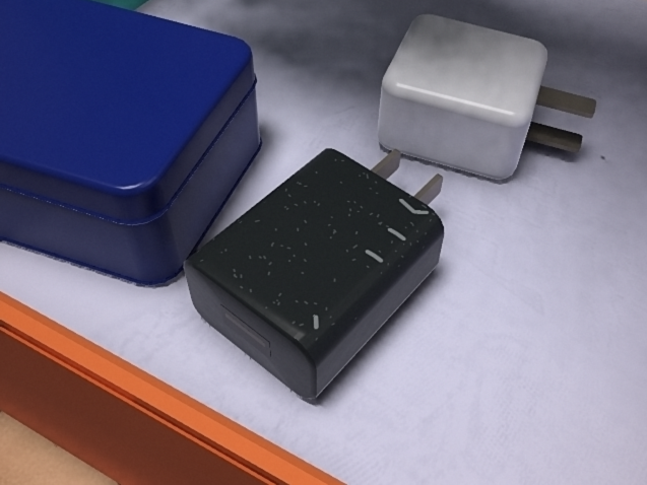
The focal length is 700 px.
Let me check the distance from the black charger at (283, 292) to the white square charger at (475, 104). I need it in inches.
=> 2.6
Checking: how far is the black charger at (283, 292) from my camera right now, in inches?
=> 5.0
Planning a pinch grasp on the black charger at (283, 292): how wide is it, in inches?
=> 1.4
